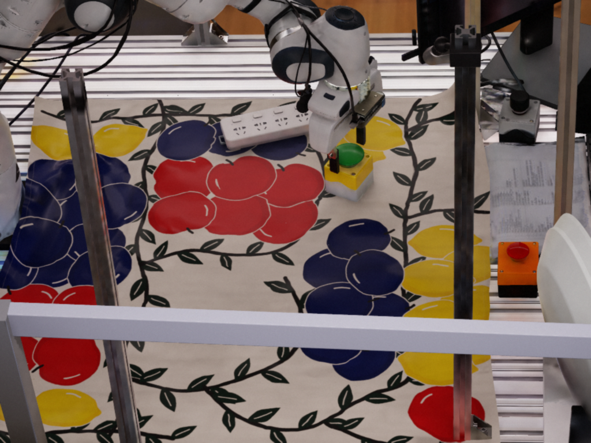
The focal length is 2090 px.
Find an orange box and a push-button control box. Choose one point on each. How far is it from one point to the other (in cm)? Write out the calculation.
Orange box: pixel (524, 258), depth ≈ 372.2 cm
Push-button control box: pixel (523, 116), depth ≈ 400.4 cm
Difference in the image plane ≈ 26.9 cm
Depth difference = 400.4 − 372.2 = 28.2 cm
Total distance = √(difference in the image plane² + depth difference²) = √(26.9² + 28.2²) = 39.0 cm
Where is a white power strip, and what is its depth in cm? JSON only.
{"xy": [245, 127], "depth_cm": 408.8}
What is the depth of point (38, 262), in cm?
389.8
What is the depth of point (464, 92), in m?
3.011
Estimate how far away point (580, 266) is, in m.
3.220
